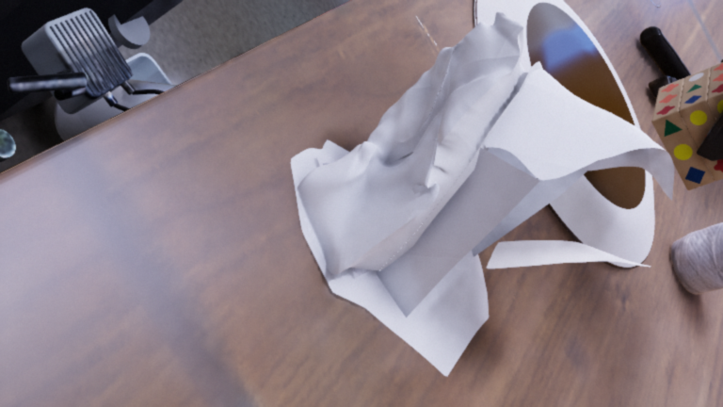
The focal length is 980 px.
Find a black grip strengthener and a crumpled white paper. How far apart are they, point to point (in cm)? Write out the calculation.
Black grip strengthener: pixel (661, 53), depth: about 98.5 cm
Crumpled white paper: pixel (437, 179), depth: about 45.0 cm
Offset across the image: about 30.2 cm
Depth offset = 98.5 - 45.0 = 53.5 cm
Straight-line distance = sqrt(offset across the image^2 + depth offset^2) = sqrt(30.2^2 + 53.5^2) = 61.4 cm
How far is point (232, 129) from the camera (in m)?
0.44
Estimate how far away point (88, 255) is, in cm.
34.9
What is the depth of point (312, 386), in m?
0.41
